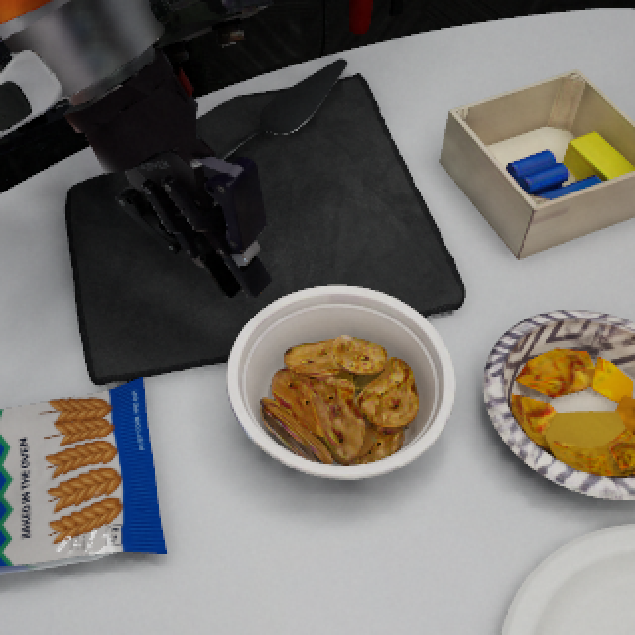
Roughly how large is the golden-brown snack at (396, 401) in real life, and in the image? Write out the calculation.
Physical size: about 4.0 cm
Opposite edges: (374, 381), (414, 418)
Size in pixels = sqrt((414 - 374)^2 + (418 - 381)^2) = 54 px
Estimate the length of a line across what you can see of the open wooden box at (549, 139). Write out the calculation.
Physical size: about 14.5 cm
Opposite edges: (529, 85), (584, 235)
Size in pixels = sqrt((584 - 529)^2 + (235 - 85)^2) = 160 px
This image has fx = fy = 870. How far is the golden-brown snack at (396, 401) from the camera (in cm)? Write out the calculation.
Depth = focal length * physical size / size in pixels = 870 * 4.0 / 54 = 64.4 cm
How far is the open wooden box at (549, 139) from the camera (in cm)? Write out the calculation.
Depth = focal length * physical size / size in pixels = 870 * 14.5 / 160 = 78.8 cm
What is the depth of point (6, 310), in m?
0.721
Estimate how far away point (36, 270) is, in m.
0.746
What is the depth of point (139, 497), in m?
0.589
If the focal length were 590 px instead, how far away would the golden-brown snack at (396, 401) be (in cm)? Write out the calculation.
Depth = focal length * physical size / size in pixels = 590 * 4.0 / 54 = 43.7 cm
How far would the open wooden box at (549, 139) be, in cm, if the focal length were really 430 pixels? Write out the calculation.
Depth = focal length * physical size / size in pixels = 430 * 14.5 / 160 = 39.0 cm
